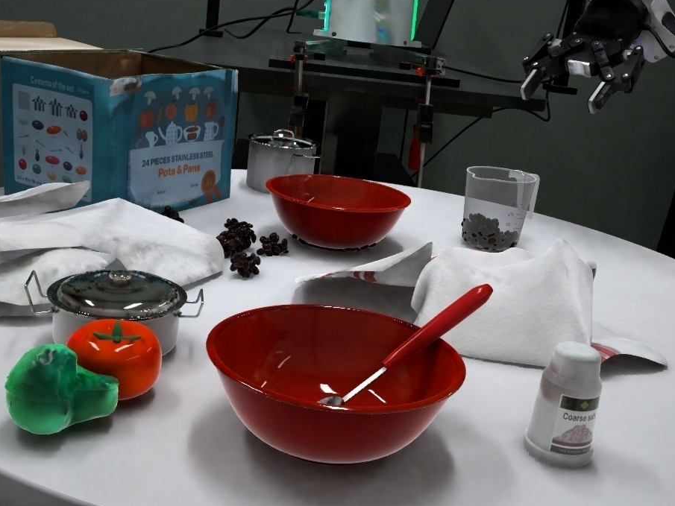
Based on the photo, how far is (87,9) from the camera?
2421 mm

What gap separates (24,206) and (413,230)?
454 millimetres

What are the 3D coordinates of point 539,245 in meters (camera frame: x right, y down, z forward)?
(0.250, -0.009, 1.054)

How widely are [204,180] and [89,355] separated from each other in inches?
20.60

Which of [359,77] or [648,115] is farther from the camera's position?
[648,115]

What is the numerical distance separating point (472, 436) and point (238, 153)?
1642 mm

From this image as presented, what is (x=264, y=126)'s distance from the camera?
2559 millimetres

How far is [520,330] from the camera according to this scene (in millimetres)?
692

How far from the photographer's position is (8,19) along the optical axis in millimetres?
2414

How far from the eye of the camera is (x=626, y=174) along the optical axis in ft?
8.82

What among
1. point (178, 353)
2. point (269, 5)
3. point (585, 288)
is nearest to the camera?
point (178, 353)

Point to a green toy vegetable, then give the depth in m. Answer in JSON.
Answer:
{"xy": [52, 396], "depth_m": 0.485}

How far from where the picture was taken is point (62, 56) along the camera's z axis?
0.99 meters

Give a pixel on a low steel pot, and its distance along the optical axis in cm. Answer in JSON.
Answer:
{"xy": [60, 317], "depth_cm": 60.0}

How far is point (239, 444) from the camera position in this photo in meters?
0.52

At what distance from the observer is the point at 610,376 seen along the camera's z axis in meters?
0.69

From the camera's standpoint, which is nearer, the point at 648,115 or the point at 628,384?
the point at 628,384

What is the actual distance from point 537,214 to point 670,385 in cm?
55.0

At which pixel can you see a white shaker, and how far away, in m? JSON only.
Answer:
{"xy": [574, 364], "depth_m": 0.531}

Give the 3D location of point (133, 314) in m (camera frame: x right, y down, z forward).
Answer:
(-0.141, 0.042, 0.593)
